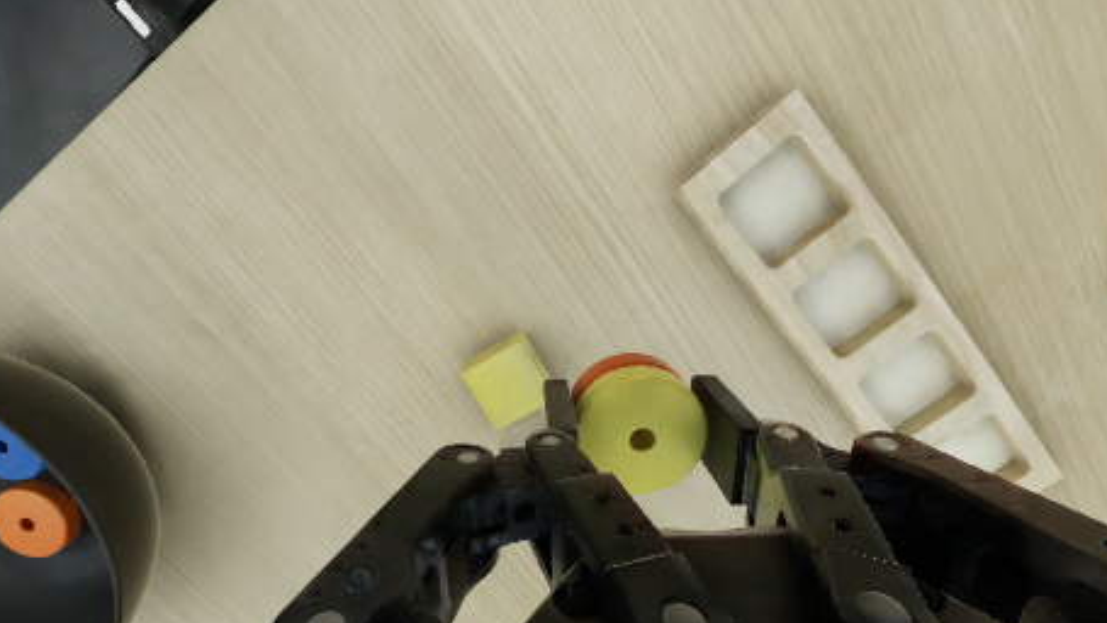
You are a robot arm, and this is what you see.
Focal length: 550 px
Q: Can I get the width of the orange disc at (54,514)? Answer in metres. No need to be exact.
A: Around 0.04 metres.
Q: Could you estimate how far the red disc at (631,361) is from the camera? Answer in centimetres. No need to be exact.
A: Around 16 centimetres.
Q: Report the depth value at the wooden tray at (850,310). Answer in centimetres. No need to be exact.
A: Around 24 centimetres.
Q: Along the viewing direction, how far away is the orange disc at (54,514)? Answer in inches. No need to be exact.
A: Around 10 inches.
